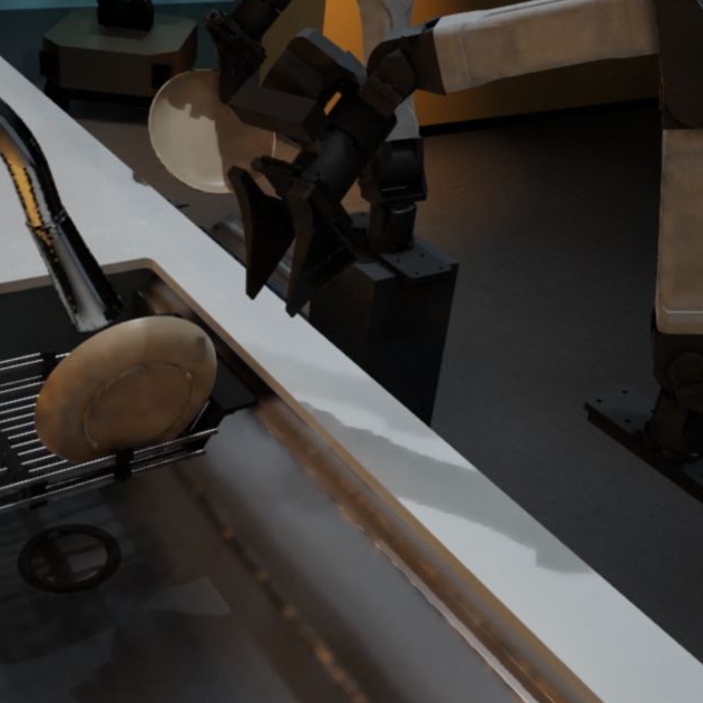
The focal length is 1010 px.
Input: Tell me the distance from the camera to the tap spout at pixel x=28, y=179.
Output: Roughly 25.3 inches from the viewpoint.
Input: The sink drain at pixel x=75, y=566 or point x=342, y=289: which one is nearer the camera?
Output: The nearer one is the sink drain at pixel x=75, y=566.
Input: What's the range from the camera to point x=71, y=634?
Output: About 40.8 inches.
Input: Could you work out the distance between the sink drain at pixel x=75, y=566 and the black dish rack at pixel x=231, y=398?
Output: I get 10.3 inches.
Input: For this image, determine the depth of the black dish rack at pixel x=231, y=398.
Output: 42.5 inches.
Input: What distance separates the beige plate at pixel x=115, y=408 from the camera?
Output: Around 38.6 inches.
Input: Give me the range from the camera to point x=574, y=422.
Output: Its depth is about 101.6 inches.
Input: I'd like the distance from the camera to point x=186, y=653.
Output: The depth is 40.6 inches.
